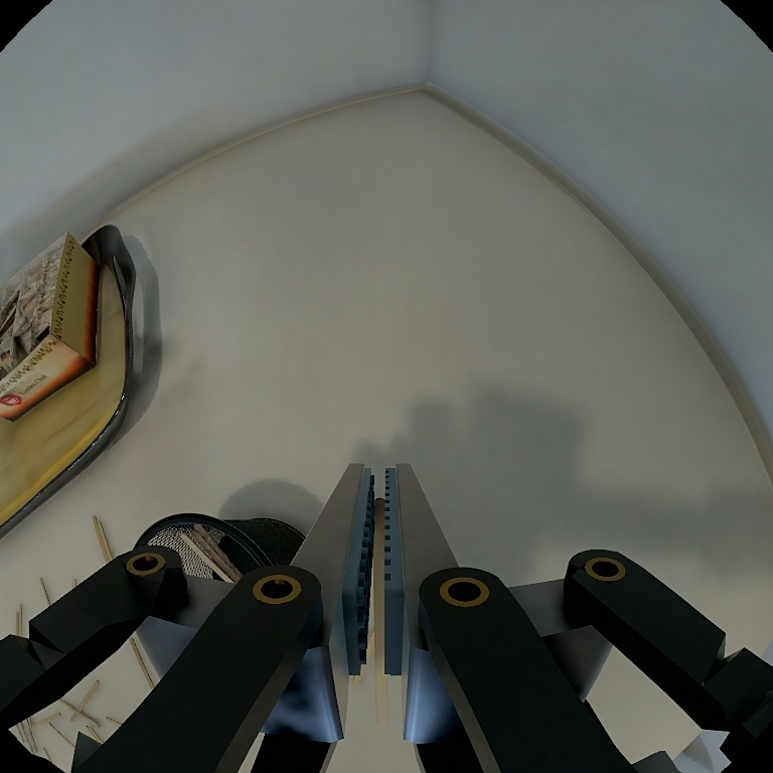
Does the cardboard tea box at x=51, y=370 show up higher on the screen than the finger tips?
Yes.
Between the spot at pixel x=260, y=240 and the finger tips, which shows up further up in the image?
The spot at pixel x=260, y=240.
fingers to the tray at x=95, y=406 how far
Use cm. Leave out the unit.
31.3
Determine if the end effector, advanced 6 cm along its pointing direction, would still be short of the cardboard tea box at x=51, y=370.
Yes.
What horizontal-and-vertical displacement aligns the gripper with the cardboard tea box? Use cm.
left: 31.8, then up: 3.8
